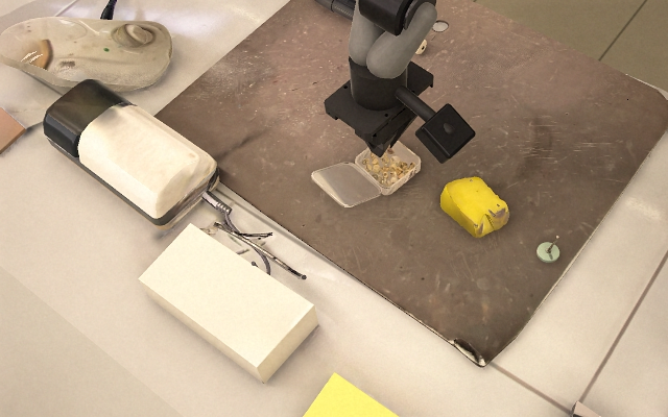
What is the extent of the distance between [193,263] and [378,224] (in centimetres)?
20.5

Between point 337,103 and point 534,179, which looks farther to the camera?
point 534,179

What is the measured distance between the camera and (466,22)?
93.4cm

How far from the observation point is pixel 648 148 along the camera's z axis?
0.799 meters

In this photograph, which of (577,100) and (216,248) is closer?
(216,248)

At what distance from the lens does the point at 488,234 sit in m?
0.752

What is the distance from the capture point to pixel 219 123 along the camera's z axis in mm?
866

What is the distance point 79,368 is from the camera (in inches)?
27.73

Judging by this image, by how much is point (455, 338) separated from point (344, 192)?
7.66 inches

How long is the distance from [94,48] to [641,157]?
67.2 centimetres

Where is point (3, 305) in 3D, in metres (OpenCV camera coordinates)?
(-0.356, 0.105, 0.750)

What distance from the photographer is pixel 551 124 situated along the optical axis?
82.8 cm

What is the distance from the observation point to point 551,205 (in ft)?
2.514

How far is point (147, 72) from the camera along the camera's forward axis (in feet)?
2.928

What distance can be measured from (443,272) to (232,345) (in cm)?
23.2

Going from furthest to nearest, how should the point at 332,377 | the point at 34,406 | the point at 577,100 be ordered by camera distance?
the point at 577,100 > the point at 34,406 > the point at 332,377

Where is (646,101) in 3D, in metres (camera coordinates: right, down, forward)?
(0.376, -0.129, 0.837)
